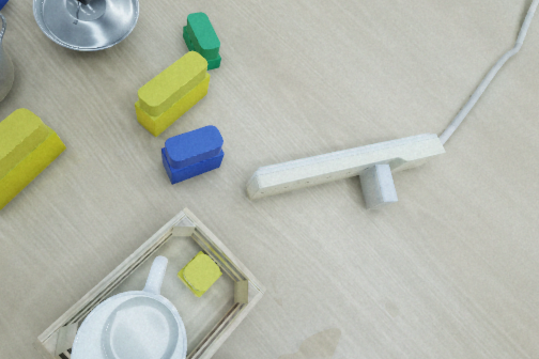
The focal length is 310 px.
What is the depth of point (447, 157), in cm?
45.9
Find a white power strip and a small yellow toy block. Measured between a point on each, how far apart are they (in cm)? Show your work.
White power strip: at (414, 149), depth: about 38.7 cm
Small yellow toy block: at (193, 277), depth: about 27.1 cm
Gap in the image plane: about 29.2 cm
Depth gap = 38.7 - 27.1 = 11.6 cm
Distance = sqrt(gap in the image plane^2 + depth gap^2) = sqrt(29.2^2 + 11.6^2) = 31.4 cm
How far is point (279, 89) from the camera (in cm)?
43.7
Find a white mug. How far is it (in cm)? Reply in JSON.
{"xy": [127, 331], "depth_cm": 28.3}
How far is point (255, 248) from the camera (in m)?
0.35
